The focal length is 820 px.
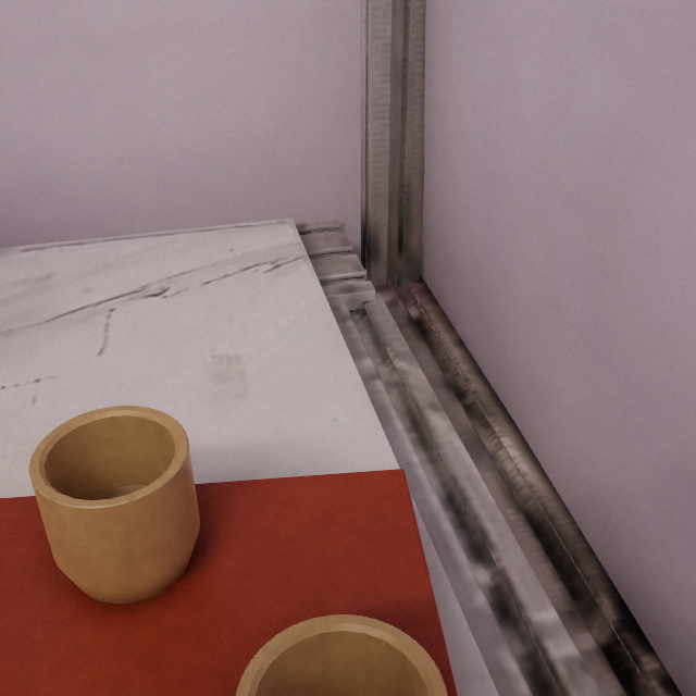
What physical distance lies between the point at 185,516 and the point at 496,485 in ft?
0.560

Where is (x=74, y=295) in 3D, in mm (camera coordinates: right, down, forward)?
(-126, -24, 378)

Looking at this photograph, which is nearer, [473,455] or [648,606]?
[648,606]

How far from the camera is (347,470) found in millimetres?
277

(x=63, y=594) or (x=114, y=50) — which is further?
(x=114, y=50)

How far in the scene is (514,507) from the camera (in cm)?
32.4

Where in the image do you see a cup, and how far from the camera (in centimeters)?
(141, 506), 18.3 centimeters

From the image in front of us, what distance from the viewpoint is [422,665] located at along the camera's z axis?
0.477 feet

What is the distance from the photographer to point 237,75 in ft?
1.389

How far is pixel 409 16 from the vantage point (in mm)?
402

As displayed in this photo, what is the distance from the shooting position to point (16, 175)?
0.425 m

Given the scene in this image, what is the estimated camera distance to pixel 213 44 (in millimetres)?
413

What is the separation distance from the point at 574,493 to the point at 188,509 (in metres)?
0.170

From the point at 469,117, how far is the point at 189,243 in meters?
0.155

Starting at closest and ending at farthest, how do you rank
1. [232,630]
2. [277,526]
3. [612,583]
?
[232,630], [277,526], [612,583]

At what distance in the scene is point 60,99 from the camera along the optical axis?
41.0 cm

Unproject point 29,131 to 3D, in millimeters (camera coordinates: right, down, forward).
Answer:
(-161, -110, 415)

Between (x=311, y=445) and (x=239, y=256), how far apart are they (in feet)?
0.495
